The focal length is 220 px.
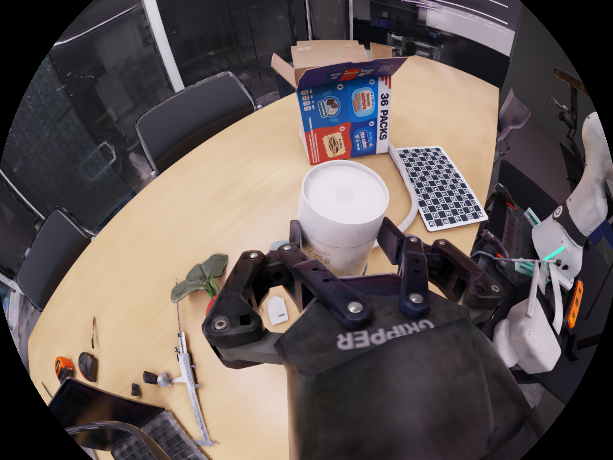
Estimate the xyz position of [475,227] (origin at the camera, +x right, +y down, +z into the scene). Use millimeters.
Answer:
(425, -5, 426)

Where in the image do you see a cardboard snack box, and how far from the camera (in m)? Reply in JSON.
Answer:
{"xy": [350, 121], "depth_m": 0.481}

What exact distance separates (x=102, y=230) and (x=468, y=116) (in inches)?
64.61

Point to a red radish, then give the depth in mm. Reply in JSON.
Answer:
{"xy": [216, 265], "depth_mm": 414}

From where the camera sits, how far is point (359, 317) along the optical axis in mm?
69

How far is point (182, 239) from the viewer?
47.9 cm

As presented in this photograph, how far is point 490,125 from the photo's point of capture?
0.712 meters

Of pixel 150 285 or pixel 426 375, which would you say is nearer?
pixel 426 375

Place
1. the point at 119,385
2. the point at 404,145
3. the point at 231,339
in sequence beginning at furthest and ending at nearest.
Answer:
the point at 404,145 > the point at 119,385 > the point at 231,339

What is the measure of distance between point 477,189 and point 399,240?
0.588 m

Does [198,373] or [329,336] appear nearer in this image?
[329,336]

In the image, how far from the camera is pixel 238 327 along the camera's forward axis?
7.1 centimetres

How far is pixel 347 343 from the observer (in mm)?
65

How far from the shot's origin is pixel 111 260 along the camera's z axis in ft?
1.516

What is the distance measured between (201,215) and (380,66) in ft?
1.794

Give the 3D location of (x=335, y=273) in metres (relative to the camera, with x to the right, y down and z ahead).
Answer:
(0.023, 0.035, 0.168)

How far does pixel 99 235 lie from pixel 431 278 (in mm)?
919

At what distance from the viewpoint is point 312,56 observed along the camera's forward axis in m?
0.461

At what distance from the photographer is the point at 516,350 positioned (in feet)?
0.762
